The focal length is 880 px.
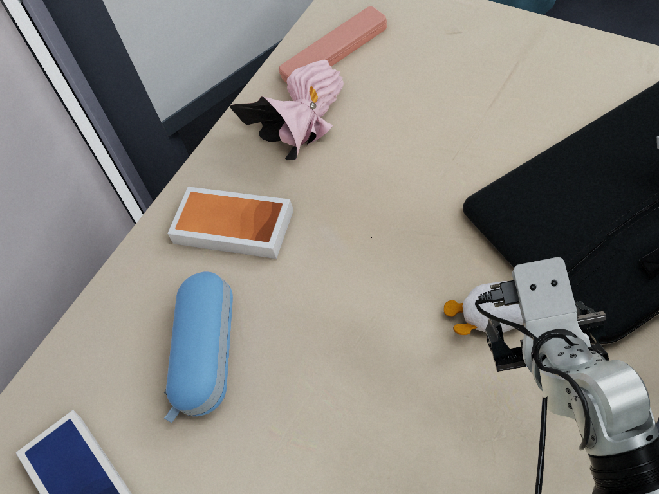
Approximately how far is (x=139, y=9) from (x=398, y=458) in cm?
94.4

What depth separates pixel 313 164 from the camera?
1373 millimetres

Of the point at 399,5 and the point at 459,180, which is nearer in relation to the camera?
the point at 459,180

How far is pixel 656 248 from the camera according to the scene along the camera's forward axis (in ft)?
3.721

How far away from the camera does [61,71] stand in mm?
1636

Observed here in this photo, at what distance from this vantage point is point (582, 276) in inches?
44.99

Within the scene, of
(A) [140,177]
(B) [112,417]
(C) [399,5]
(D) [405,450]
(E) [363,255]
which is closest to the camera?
(D) [405,450]

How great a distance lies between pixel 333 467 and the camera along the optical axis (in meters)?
1.097

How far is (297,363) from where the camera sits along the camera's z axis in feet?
3.891

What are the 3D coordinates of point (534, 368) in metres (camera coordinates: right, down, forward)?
(0.187, 0.110, 0.806)

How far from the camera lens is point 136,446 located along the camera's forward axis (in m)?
1.157

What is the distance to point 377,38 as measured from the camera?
59.19 inches

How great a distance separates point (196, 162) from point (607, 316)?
67.7cm

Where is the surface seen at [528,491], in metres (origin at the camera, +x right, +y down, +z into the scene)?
(0.234, 0.288, 1.042)

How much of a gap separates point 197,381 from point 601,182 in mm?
604

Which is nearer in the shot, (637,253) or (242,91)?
(637,253)

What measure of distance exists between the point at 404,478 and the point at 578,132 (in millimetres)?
568
